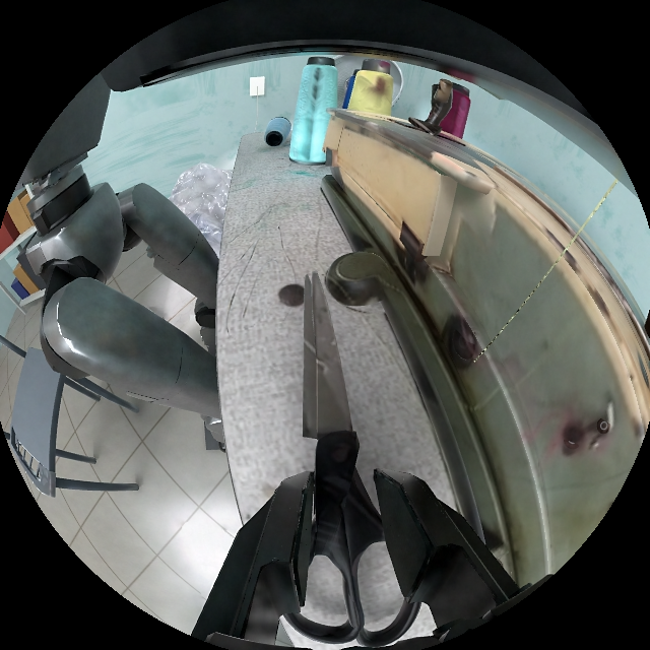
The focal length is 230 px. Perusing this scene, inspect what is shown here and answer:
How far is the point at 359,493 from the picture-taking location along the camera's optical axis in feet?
0.22

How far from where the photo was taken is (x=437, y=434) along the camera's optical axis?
9.9 centimetres

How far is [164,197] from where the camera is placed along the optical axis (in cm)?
29.1

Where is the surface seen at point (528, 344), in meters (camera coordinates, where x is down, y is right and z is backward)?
(0.008, 0.078, -0.065)

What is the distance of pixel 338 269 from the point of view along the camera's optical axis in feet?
0.47

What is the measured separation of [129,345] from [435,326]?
0.843ft

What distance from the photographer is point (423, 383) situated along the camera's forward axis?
109 millimetres

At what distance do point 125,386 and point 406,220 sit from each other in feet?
0.95

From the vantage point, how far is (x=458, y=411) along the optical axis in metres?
0.10

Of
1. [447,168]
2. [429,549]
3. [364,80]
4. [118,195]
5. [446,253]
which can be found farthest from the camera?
[118,195]

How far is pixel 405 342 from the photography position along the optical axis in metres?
0.12

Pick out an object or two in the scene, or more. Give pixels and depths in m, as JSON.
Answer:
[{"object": "black handled scissors", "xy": [323, 387], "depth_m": 0.092}, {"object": "grey chair", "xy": [73, 384], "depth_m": 0.492}]

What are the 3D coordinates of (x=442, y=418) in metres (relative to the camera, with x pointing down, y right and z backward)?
(0.044, 0.055, -0.095)

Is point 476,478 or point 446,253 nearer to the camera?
point 476,478

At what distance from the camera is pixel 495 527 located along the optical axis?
0.06 m

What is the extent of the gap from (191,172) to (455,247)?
1249mm

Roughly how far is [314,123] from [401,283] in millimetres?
260

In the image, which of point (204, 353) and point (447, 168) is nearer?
point (447, 168)
